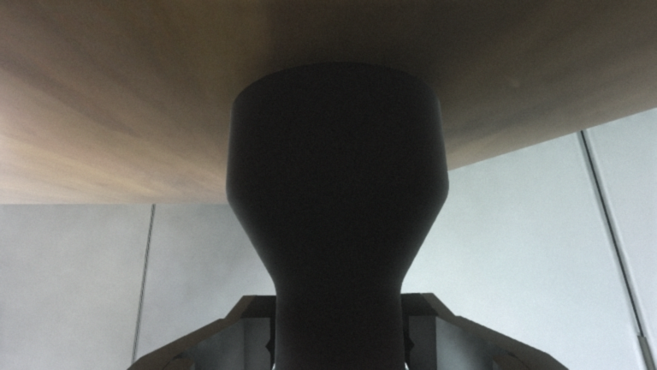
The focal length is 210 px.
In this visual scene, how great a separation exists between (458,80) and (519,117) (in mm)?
61

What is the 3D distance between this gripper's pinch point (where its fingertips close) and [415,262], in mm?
284

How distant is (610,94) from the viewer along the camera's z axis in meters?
0.093

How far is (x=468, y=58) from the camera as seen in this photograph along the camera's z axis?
70 mm

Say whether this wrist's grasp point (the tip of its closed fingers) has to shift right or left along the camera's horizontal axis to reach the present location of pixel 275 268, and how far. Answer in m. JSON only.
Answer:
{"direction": "left", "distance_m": 0.019}

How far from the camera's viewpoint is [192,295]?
385mm

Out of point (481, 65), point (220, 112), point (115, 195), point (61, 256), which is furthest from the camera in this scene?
point (61, 256)

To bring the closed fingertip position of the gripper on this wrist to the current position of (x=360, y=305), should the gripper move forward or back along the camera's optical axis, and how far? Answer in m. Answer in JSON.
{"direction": "back", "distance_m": 0.027}

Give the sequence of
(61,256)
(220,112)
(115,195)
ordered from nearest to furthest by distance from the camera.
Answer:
1. (220,112)
2. (115,195)
3. (61,256)

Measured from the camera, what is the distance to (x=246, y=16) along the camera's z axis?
0.053 meters

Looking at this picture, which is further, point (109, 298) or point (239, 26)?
point (109, 298)

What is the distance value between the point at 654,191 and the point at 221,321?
0.277 m

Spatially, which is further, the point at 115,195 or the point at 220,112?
the point at 115,195

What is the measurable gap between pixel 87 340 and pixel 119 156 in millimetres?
400

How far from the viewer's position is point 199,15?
0.053m

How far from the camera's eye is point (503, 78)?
80 mm

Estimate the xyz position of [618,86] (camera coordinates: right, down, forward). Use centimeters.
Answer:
(12.2, -4.1, 8.8)

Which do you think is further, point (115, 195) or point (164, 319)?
point (164, 319)

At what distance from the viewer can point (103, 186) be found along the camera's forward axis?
23.2 centimetres

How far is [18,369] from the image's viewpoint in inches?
11.90

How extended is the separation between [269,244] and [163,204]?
454 millimetres

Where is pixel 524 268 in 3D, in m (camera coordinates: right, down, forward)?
(0.195, 0.083, 0.208)

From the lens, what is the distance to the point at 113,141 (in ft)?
0.401

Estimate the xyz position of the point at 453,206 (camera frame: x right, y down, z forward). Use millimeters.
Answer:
(165, 29, 276)

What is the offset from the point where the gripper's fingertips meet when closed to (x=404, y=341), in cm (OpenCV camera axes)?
(2.1, 0.2, -1.4)

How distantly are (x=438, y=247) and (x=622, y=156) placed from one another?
18.5cm

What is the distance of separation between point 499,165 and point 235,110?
10.88 inches
